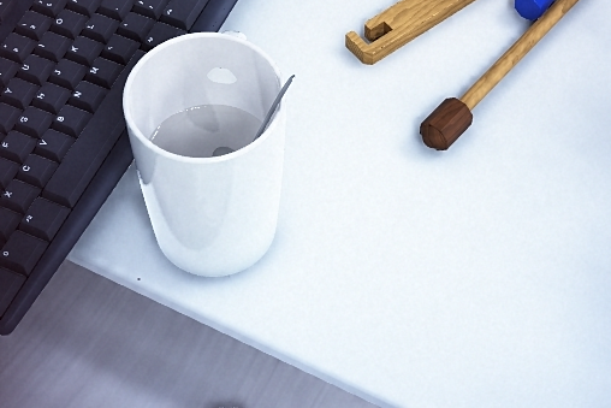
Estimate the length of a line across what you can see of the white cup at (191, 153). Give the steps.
True size ≈ 7.8 cm
Opposite edges: (132, 153), (283, 153)
Size in the image = 283 - 132 = 151 px
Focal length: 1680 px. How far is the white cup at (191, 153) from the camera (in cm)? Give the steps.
Depth = focal length · true size / size in the image = 1680 · 7.8 / 151 = 86.8 cm
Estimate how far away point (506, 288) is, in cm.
93.9
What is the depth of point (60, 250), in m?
0.922
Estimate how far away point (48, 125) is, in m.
0.969
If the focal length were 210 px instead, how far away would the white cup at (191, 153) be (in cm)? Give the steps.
Depth = focal length · true size / size in the image = 210 · 7.8 / 151 = 10.8 cm
